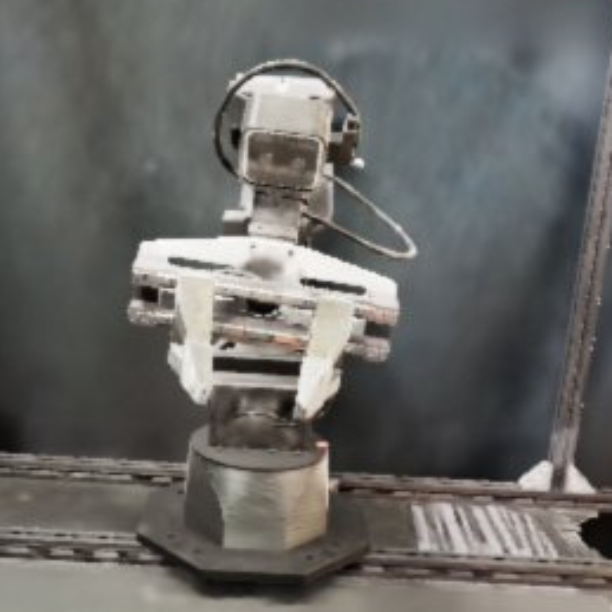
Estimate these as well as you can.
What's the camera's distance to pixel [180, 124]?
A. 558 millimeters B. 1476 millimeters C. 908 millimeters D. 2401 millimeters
C.
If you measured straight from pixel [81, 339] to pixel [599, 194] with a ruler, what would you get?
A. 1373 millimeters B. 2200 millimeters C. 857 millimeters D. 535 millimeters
D.
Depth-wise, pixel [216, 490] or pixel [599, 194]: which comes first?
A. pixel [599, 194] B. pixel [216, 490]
B.
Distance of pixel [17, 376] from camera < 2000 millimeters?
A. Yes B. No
A.
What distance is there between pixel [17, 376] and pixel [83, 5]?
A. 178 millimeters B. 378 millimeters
B.
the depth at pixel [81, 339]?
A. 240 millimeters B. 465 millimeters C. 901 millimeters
C.
